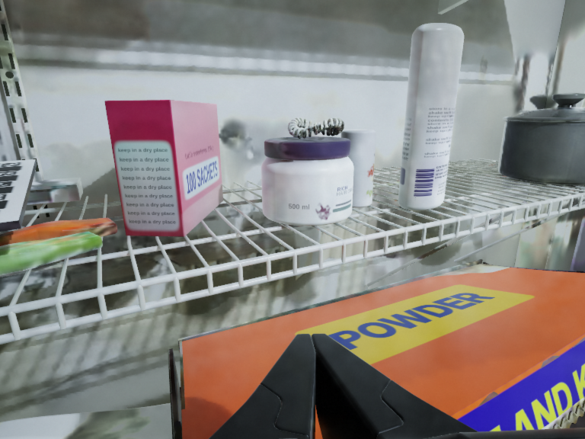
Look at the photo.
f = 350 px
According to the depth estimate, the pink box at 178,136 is thirty-two centimetres from the camera.
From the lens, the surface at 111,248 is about fifty-five centimetres away.
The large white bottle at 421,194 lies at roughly forty-one centimetres from the camera.
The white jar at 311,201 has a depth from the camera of thirty-six centimetres.
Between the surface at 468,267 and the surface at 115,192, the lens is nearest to the surface at 468,267.
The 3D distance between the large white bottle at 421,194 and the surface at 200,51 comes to forty centimetres.
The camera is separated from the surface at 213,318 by sixty-seven centimetres.
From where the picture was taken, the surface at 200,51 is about fifty-four centimetres away.
